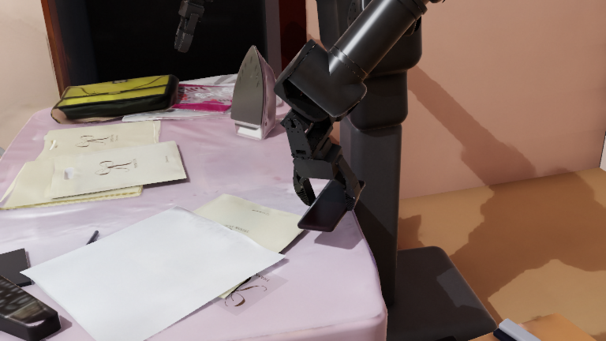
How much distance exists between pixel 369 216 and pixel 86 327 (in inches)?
35.00

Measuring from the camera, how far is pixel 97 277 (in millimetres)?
1149

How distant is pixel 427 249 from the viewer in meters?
2.139

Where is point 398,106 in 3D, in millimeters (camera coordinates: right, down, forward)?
(240, -159, 1574)

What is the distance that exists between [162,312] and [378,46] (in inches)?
22.24

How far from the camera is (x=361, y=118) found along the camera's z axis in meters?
1.574

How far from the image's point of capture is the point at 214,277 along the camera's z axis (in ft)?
3.717

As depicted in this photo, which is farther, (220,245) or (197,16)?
(197,16)

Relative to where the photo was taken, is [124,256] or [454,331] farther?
[454,331]

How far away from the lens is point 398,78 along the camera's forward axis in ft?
5.061

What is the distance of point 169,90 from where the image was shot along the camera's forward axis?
195.8cm

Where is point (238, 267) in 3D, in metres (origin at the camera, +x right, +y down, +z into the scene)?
(-0.118, 0.179, 1.157)

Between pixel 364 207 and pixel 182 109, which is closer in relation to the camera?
pixel 364 207

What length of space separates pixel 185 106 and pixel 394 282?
2.756 feet

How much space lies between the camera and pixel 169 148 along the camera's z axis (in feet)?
5.535

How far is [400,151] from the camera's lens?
5.474 ft

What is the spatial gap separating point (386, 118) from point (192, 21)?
0.727 m

